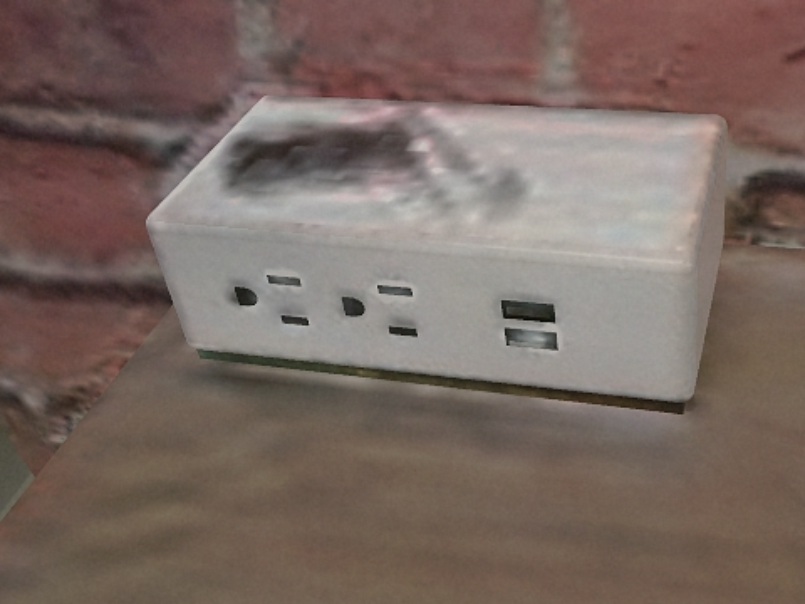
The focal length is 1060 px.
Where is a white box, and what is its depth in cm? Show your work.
Location: (368, 195)
Endpoints: (150, 238), (719, 265)
Apparent size = sqrt((719 - 150)**2 + (265 - 238)**2) = 570 px
Real size ~ 14.2 cm
Depth = focal length * real size / apparent size = 1060 * 14.2 / 570 = 26.4 cm
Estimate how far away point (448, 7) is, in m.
0.318
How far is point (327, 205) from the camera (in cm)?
26.5
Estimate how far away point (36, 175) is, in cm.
40.1
